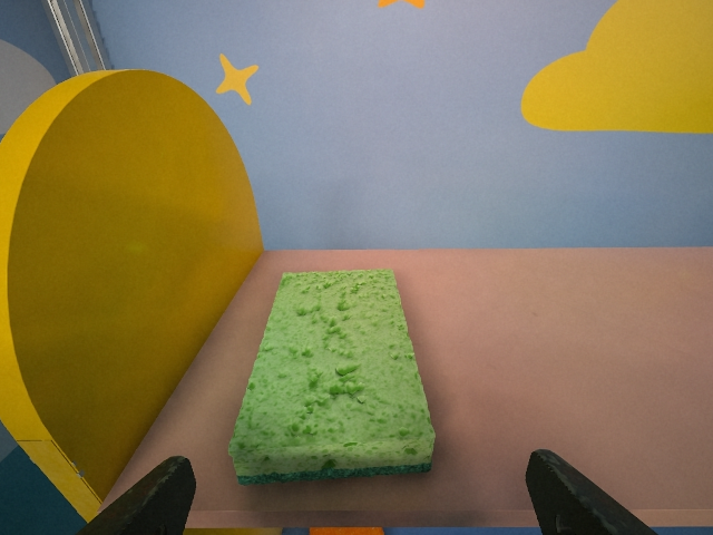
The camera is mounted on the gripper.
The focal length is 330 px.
(1) Camera-to-green cleaning sponge near (368,389) range?
Solution: 12.9 cm
(2) From the camera, how far is the spot at (466,447)?
Solution: 12.7 cm
(3) In this image, which is closer: the spot at (651,412) or the spot at (479,279)?
Solution: the spot at (651,412)
(4) Note to self: check how much farther the spot at (702,6) is from the camera than the spot at (597,341).
Solution: 9.3 cm
(5) The spot at (369,508) is how far from the camera?
Solution: 11.1 cm
(6) how far apart the spot at (651,412) and the green cleaning sponge near (368,389)
Solution: 12.3 cm
(7) Estimate how far from the lens the spot at (143,323) is.
Solution: 13.7 cm
